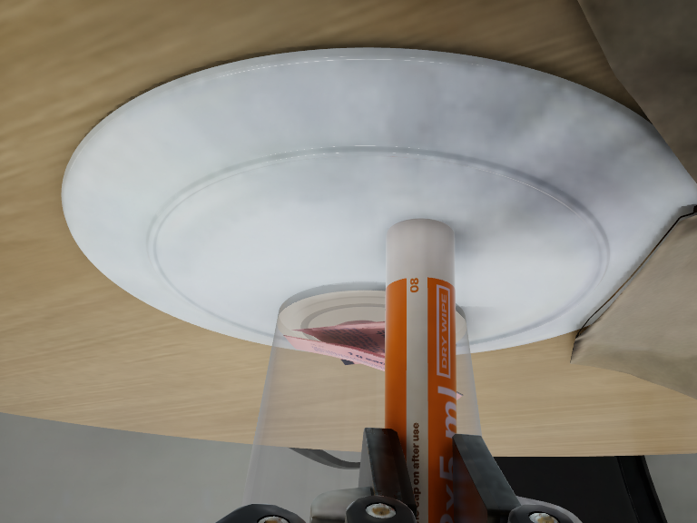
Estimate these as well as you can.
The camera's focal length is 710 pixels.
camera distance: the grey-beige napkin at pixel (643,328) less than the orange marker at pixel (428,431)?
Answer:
No.
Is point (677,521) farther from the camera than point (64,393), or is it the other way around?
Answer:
Point (677,521).
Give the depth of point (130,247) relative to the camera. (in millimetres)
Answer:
Close to 214 mm.
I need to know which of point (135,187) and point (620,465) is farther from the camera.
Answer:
Point (620,465) is deeper.
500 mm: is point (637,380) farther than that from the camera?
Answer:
No.
